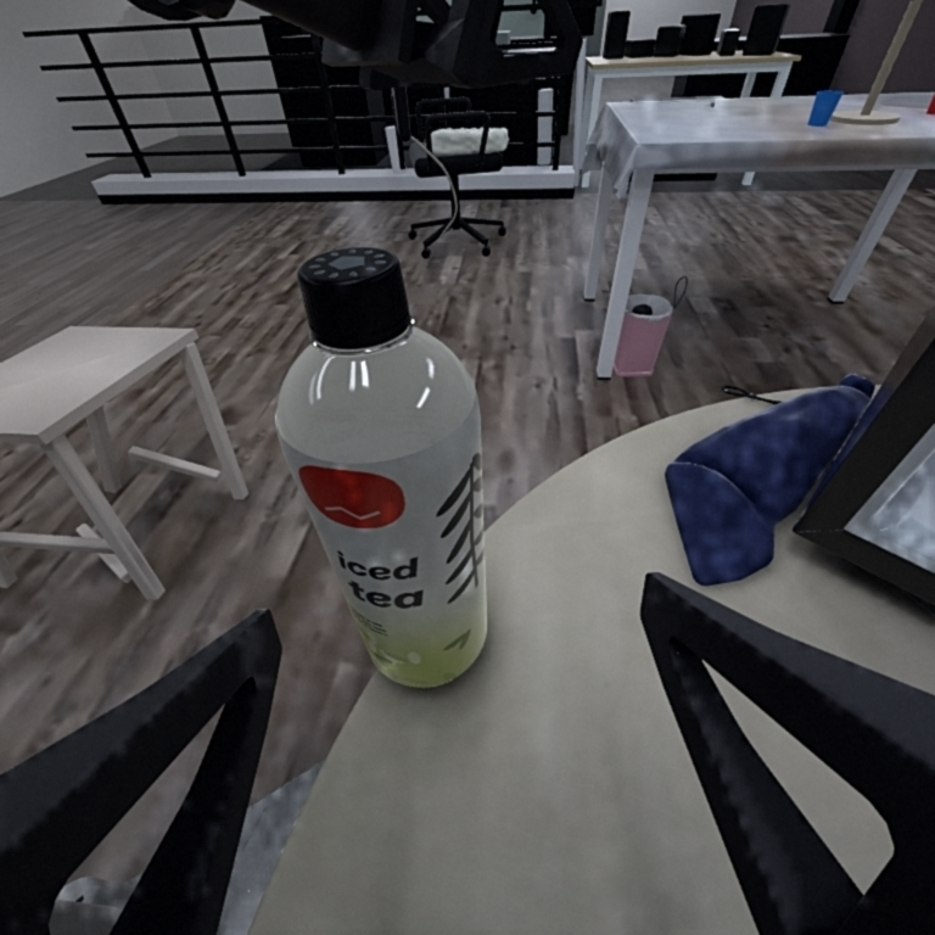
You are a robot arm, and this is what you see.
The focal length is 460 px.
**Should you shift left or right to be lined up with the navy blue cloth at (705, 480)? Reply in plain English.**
The lateral correction needed for the navy blue cloth at (705, 480) is to the right.

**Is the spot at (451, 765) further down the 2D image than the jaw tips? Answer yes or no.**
Yes.

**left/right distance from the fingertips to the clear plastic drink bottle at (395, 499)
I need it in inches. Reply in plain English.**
The sideways correction needed to align the end effector with the clear plastic drink bottle at (395, 499) is 0.8 inches left.

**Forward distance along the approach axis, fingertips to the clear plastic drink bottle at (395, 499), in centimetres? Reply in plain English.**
Counting only the direction the gripper points, the clear plastic drink bottle at (395, 499) is ahead of the jaw tips by 4.6 centimetres.

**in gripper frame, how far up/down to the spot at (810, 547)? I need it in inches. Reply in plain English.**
In the gripper's frame, the vertical correction needed to align with the spot at (810, 547) is 4.5 inches down.

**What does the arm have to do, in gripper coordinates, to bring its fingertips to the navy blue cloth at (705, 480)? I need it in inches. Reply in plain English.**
In the gripper's frame, the offset from the fingertips to the navy blue cloth at (705, 480) is 7.5 inches right, 3.2 inches down and 8.1 inches forward.

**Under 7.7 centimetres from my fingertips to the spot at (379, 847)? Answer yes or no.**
no

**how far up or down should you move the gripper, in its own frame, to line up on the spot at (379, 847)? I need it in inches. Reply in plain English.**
The TCP, moving up or down in the gripper's frame to center on the spot at (379, 847), needs to go 6.8 inches down.

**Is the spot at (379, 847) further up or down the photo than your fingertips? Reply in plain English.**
The spot at (379, 847) is further down in the photo.

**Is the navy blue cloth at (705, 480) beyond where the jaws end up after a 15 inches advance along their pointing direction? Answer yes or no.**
no

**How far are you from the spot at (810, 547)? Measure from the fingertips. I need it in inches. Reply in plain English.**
From the end effector fingertips to the spot at (810, 547) it is 12.7 inches.

